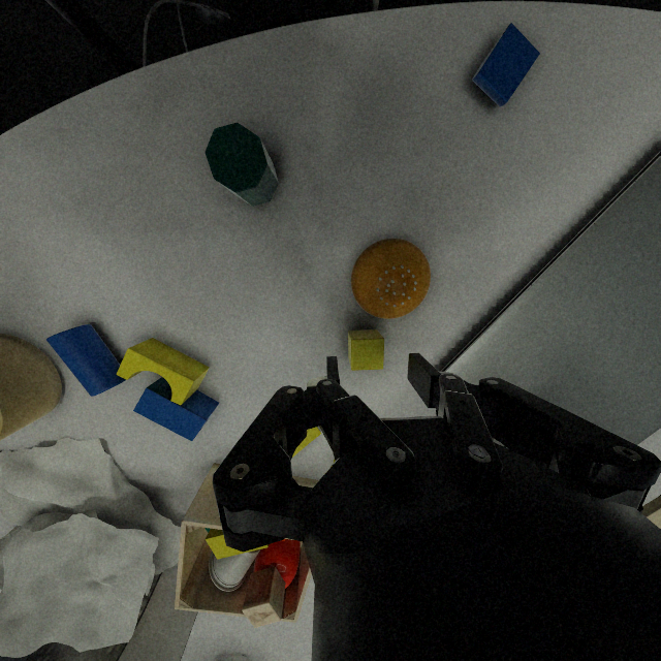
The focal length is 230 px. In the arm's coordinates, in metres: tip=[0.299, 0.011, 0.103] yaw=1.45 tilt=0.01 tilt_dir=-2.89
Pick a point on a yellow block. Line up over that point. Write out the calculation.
Yellow block: at (368, 349)
Spot straight below the gripper: (364, 350)
Gap right in the picture ~ 0.004 m
Gap up in the picture ~ 0.000 m
Picture right, in the arm's axes = (cos(yaw), sin(yaw)) = (cos(1.45), sin(1.45)) = (0.121, 0.993)
Picture up, in the arm's axes = (-sin(yaw), cos(yaw)) = (-0.993, 0.121)
Move = gap right * picture right + gap up * picture up = 0.004 * (0.121, 0.993) + 0.000 * (-0.993, 0.121) = (0.000, 0.004) m
New position = tip + move = (0.299, 0.011) + (0.000, 0.004) = (0.299, 0.015) m
Length of the move = sqrt(0.000**2 + 0.004**2) = 0.004 m
Already lined up (within 0.02 m)? 0.004 < 0.02, so yes
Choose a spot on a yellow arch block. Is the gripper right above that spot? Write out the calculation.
Yellow arch block: at (139, 359)
Spot straight below the gripper: (364, 350)
Gap right in the picture ~ -0.194 m
Gap up in the picture ~ 0.000 m
Picture right, in the arm's axes = (cos(yaw), sin(yaw)) = (cos(1.45), sin(1.45)) = (0.121, 0.993)
Picture up, in the arm's axes = (-sin(yaw), cos(yaw)) = (-0.993, 0.121)
Move = gap right * picture right + gap up * picture up = -0.194 * (0.121, 0.993) + 0.000 * (-0.993, 0.121) = (-0.023, -0.193) m
New position = tip + move = (0.299, 0.011) + (-0.023, -0.193) = (0.276, -0.182) m
Length of the move = sqrt((-0.023)**2 + (-0.193)**2) = 0.194 m
Lined up (within 0.02 m)? 0.194 >= 0.02, so no
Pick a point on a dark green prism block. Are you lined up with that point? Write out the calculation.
Dark green prism block: at (235, 156)
Spot straight below the gripper: (364, 350)
Gap right in the picture ~ -0.087 m
Gap up in the picture ~ 0.144 m
Picture right, in the arm's axes = (cos(yaw), sin(yaw)) = (cos(1.45), sin(1.45)) = (0.121, 0.993)
Picture up, in the arm's axes = (-sin(yaw), cos(yaw)) = (-0.993, 0.121)
Move = gap right * picture right + gap up * picture up = -0.087 * (0.121, 0.993) + 0.144 * (-0.993, 0.121) = (-0.154, -0.069) m
New position = tip + move = (0.299, 0.011) + (-0.154, -0.069) = (0.145, -0.058) m
Length of the move = sqrt((-0.154)**2 + (-0.069)**2) = 0.169 m
Lined up (within 0.02 m)? 0.169 >= 0.02, so no
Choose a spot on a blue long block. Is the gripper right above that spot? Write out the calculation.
Blue long block: at (192, 413)
Spot straight below the gripper: (364, 350)
Gap right in the picture ~ -0.160 m
Gap up in the picture ~ -0.056 m
Picture right, in the arm's axes = (cos(yaw), sin(yaw)) = (cos(1.45), sin(1.45)) = (0.121, 0.993)
Picture up, in the arm's axes = (-sin(yaw), cos(yaw)) = (-0.993, 0.121)
Move = gap right * picture right + gap up * picture up = -0.160 * (0.121, 0.993) + (-0.056) * (-0.993, 0.121) = (0.036, -0.166) m
New position = tip + move = (0.299, 0.011) + (0.036, -0.166) = (0.335, -0.155) m
Length of the move = sqrt(0.036**2 + (-0.166)**2) = 0.170 m
Lined up (within 0.02 m)? 0.170 >= 0.02, so no
